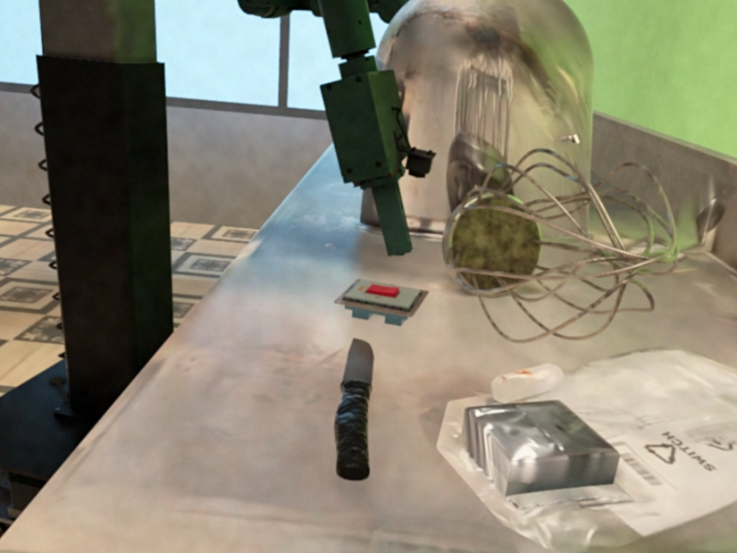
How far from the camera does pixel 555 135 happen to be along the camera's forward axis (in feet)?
2.82

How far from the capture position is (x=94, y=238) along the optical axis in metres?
1.06

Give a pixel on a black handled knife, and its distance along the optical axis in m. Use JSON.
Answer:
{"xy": [356, 362], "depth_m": 0.587}

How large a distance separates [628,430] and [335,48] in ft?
1.37

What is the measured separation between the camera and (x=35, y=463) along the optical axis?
1045mm

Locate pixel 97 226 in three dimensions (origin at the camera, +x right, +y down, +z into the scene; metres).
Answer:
(-0.419, -0.077, 1.051)

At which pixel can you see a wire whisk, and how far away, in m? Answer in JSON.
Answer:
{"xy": [498, 239], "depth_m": 0.787}

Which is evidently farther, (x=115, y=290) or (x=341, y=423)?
(x=115, y=290)

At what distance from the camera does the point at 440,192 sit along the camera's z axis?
85.9cm

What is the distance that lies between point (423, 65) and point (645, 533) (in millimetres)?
633

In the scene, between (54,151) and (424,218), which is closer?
(424,218)

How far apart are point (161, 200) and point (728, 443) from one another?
36.08 inches

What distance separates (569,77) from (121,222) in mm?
679

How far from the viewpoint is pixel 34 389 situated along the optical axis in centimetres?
126.0

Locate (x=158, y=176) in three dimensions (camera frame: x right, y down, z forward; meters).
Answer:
(-0.341, -0.162, 1.107)

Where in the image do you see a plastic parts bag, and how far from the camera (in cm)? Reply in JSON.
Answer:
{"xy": [606, 475], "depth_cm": 43.8}

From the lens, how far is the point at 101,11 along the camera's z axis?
0.96 metres

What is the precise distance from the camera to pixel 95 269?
3.529 ft

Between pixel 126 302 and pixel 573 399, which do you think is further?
pixel 126 302

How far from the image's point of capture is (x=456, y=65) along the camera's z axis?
0.84m
